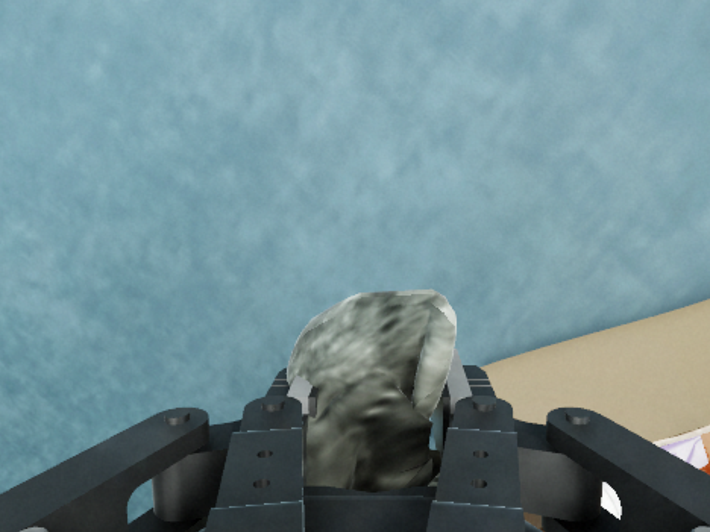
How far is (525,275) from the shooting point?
398 mm

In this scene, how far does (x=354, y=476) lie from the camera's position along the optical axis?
14.2 centimetres

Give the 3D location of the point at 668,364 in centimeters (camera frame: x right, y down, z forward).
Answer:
(16.9, 5.3, 32.5)

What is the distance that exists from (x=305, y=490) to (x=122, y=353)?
13.99 inches

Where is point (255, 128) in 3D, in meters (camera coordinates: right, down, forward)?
(-0.061, -0.086, 0.391)

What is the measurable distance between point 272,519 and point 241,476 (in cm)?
1.7

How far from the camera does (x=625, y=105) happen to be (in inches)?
14.69

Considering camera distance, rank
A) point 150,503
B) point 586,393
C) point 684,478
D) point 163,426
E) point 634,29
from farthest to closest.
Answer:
point 150,503
point 634,29
point 586,393
point 163,426
point 684,478

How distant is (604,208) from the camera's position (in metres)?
0.386

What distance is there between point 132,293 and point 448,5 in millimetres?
270

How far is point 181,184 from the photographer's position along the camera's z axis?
40.1cm

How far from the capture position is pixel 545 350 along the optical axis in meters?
0.398

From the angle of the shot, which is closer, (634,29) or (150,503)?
(634,29)

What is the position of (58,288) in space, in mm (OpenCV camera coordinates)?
(-193, 15, 420)

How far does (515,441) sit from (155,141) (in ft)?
1.139

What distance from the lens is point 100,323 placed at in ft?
1.389

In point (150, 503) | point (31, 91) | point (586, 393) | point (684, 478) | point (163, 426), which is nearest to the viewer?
point (684, 478)

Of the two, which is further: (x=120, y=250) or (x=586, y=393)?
(x=120, y=250)

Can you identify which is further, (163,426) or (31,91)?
(31,91)

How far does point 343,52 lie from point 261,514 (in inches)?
13.34

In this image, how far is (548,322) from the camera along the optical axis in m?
0.403

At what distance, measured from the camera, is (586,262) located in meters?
0.394
